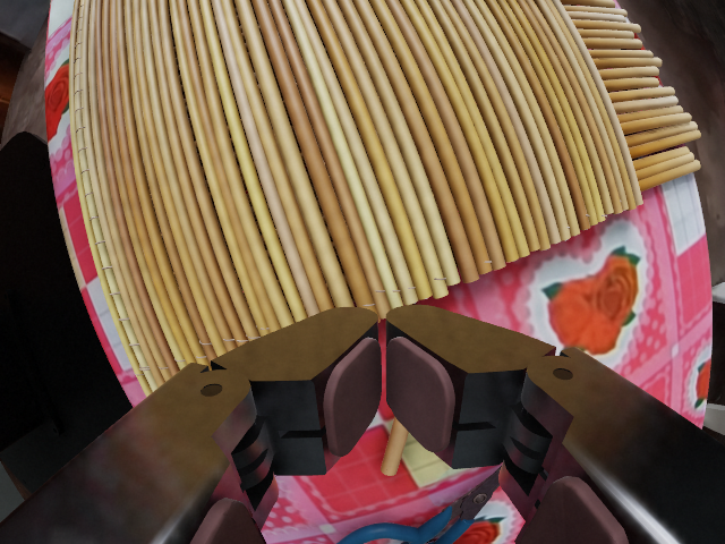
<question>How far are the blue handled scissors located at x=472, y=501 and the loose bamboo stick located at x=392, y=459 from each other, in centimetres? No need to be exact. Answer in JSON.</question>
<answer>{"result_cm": 7}</answer>
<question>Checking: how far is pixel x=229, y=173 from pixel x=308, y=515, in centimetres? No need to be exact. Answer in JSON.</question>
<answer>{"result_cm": 22}</answer>
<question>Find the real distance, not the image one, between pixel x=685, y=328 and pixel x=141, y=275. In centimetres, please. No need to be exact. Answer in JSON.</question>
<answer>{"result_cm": 38}</answer>
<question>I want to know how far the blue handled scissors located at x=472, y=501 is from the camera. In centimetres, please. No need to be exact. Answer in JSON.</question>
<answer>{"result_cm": 17}</answer>
